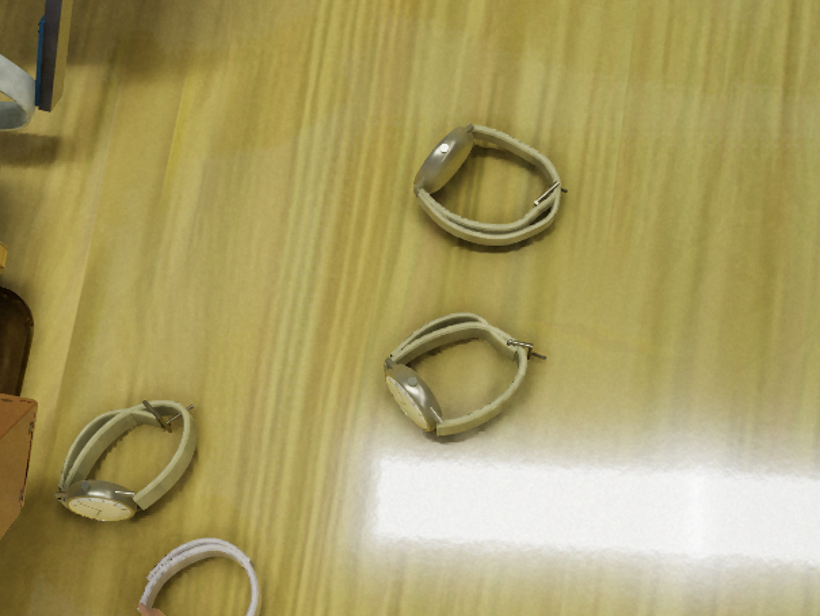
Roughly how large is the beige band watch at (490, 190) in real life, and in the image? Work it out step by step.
True span ≈ 6.1 cm
Edges: (427, 158), (552, 221)
Span in the image = √((552 - 427)² + (221 - 158)²) = 140 px
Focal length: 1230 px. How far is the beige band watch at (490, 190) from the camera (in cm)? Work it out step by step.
Depth = focal length × true span / span in the image = 1230 × 6.1 / 140 = 53.6 cm
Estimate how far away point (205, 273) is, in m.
0.582
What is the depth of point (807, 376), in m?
0.498
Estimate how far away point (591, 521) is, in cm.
50.7
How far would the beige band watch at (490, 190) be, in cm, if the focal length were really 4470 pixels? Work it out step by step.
Depth = focal length × true span / span in the image = 4470 × 6.1 / 140 = 194.8 cm
